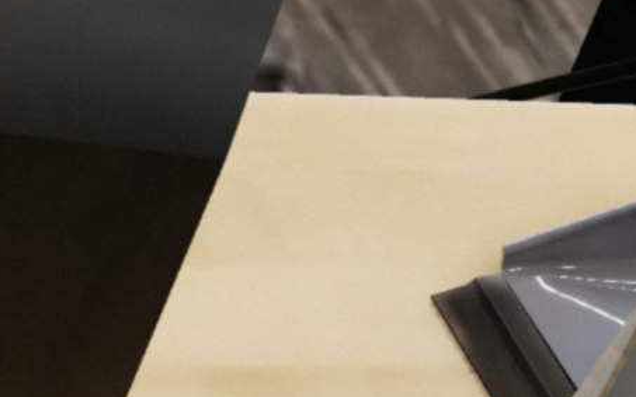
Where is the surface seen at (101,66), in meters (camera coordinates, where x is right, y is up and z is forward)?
(-0.028, 0.017, 0.453)

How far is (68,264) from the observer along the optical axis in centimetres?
46.9

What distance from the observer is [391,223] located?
0.69 meters

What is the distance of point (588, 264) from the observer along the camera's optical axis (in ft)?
2.24

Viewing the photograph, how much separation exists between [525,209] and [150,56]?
257 millimetres

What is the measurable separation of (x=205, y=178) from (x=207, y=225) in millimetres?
212

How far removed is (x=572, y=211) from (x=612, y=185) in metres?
0.01

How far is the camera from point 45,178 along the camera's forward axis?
1.498 feet

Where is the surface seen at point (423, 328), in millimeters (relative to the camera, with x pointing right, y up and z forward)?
(20, -25, 667)

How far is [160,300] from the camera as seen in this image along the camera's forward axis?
1.560ft

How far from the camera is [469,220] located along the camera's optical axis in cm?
69.5

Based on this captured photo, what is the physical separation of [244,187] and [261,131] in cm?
1.9

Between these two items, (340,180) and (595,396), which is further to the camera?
(340,180)

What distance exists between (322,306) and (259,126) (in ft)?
0.17

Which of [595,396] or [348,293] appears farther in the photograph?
[348,293]

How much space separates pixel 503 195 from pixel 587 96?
595 mm

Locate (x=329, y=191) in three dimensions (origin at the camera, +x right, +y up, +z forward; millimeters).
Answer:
(2, 1, 690)

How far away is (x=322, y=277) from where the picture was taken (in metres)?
0.67

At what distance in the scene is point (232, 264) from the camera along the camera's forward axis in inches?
26.18

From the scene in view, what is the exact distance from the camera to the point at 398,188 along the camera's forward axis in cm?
69.6

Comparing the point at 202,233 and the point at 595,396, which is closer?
the point at 595,396
